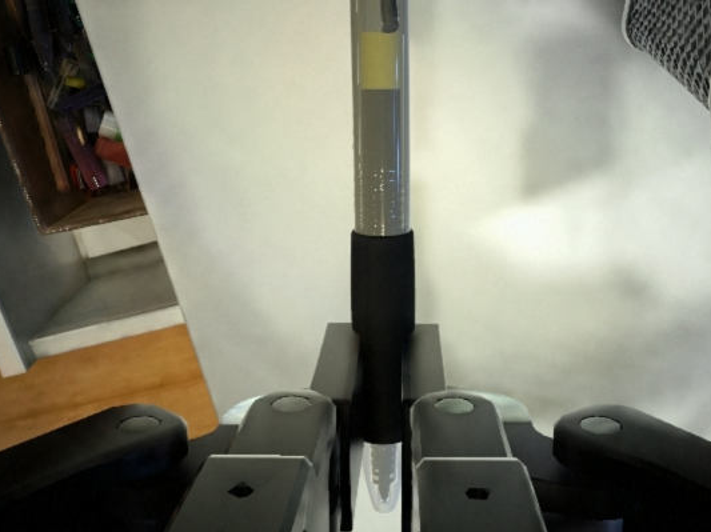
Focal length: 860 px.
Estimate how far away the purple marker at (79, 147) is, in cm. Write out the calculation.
Real size ≈ 4.6 cm
Edges: (65, 117), (99, 186)
Size in the image = √((99 − 65)² + (186 − 117)²) = 77 px
Distance = focal length × real size ÷ size in the image = 860 × 4.6 ÷ 77 = 51.4 cm
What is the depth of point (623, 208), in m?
0.221
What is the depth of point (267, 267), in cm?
22.4
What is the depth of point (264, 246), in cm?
22.3
